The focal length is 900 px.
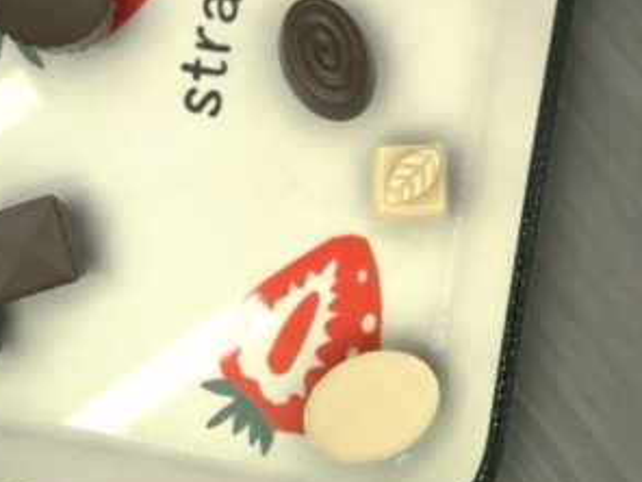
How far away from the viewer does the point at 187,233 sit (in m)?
0.270

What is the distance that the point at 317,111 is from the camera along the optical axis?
266 millimetres

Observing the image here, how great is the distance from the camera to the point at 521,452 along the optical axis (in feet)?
0.876

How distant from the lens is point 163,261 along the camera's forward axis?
0.887 feet

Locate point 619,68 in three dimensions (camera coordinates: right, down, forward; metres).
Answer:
(0.090, -0.052, 0.271)

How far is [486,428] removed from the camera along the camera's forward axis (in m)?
0.251

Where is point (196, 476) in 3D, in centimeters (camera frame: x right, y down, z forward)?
(-3.6, 6.8, 26.4)

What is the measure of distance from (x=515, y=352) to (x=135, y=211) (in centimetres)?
11.9

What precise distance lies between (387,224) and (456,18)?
0.217 feet

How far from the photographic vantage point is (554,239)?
0.883 feet

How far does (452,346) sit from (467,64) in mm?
84

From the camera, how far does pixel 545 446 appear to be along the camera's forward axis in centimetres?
26.7

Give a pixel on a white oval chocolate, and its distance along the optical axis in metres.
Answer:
(369, 415), 0.253 metres

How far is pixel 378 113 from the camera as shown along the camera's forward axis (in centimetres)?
26.9

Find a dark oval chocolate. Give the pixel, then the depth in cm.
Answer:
(53, 1), 25.8 cm

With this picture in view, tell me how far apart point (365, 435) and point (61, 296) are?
3.94 inches
